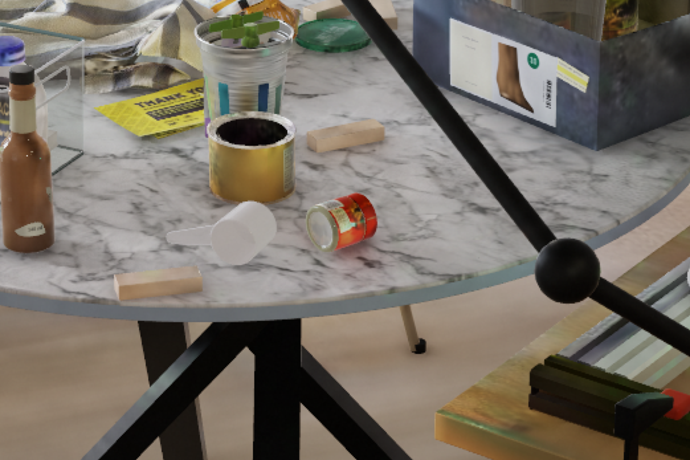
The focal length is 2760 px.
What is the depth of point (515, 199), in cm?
185.5
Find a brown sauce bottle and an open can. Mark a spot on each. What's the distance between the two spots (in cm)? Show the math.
Brown sauce bottle: pixel (25, 204), depth ≈ 252.8 cm
Open can: pixel (254, 155), depth ≈ 262.1 cm
Gap in the image plane ≈ 21.6 cm
Depth gap = 262.1 - 252.8 = 9.3 cm
Distance = sqrt(gap in the image plane^2 + depth gap^2) = sqrt(21.6^2 + 9.3^2) = 23.5 cm
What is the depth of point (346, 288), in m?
2.476
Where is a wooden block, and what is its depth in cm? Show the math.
Pixel: (337, 138)
Edge pixels: (307, 143), (385, 128)
Span in the image = sqrt((385 - 307)^2 + (143 - 128)^2) = 79 px
True span ≈ 8.1 cm
Distance from the camera = focal length * true span / span in the image = 2760 * 8.1 / 79 = 283.0 cm
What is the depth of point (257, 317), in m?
2.457
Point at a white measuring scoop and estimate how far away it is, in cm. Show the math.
Pixel: (225, 237)
Edge pixels: (217, 221), (235, 265)
Span in the image = sqrt((235 - 217)^2 + (265 - 221)^2) = 48 px
True span ≈ 4.4 cm
Distance from the camera = focal length * true span / span in the image = 2760 * 4.4 / 48 = 253.0 cm
